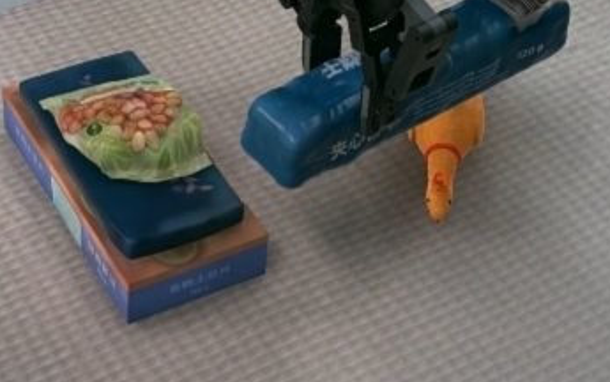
Query: Give me the depth of the green snack bag at 129,135.
Result: 972 mm
Query: What distance is the snack box at 250,239 from the camera at?
Result: 968 mm
Query: Is the long blue snack package at 292,154 out past 400 mm from the camera? (Y/N)
Result: Y
